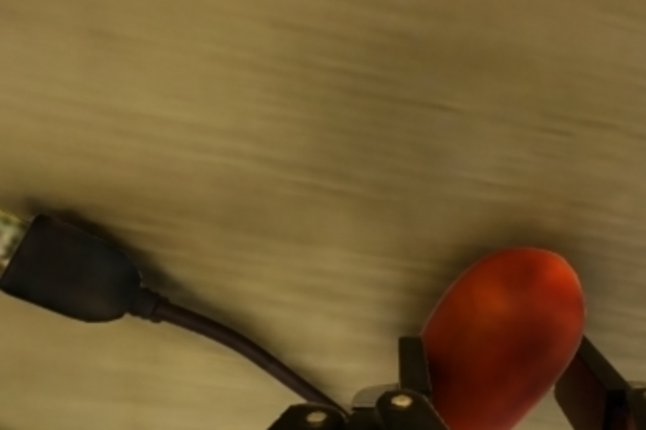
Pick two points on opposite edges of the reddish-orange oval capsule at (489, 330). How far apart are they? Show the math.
Actual size ≈ 4.0 cm
Opposite edges: (446, 293), (554, 386)
Size in the image = √((554 - 446)² + (386 - 293)²) = 143 px
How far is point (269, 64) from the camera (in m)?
0.11
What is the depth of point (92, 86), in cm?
11.7
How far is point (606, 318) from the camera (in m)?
0.17
